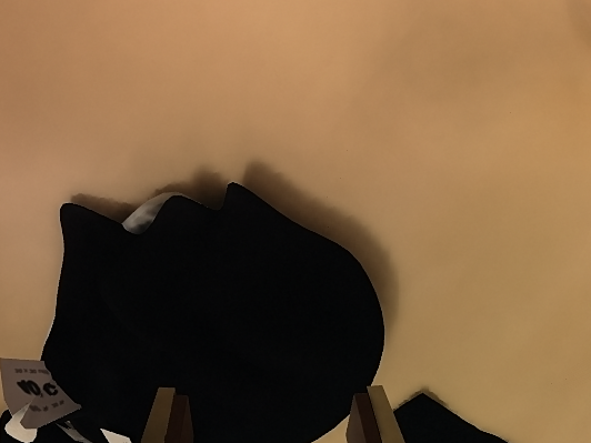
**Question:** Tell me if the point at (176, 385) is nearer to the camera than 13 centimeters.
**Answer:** No

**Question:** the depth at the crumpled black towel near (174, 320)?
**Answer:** 19.2 centimeters

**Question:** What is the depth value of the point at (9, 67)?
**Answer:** 20.4 centimeters

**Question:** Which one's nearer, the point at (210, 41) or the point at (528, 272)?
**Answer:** The point at (210, 41)

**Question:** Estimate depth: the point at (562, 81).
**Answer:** 21.5 centimeters

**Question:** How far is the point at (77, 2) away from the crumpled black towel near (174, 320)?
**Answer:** 18.2 centimeters

